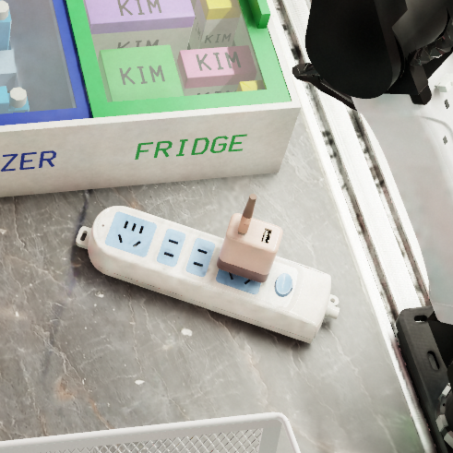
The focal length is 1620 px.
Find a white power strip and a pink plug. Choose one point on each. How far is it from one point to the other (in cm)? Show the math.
White power strip: pixel (141, 259), depth ≈ 125.4 cm
Pink plug: pixel (247, 259), depth ≈ 122.9 cm
Gap across the image ≈ 7.9 cm
Depth gap = 125.4 - 122.9 = 2.5 cm
Total distance = √(gap across the image² + depth gap²) = √(7.9² + 2.5²) = 8.3 cm
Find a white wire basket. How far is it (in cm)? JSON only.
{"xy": [86, 444], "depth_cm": 75.8}
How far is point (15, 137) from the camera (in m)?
1.252
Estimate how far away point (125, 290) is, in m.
1.271
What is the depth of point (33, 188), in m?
1.312
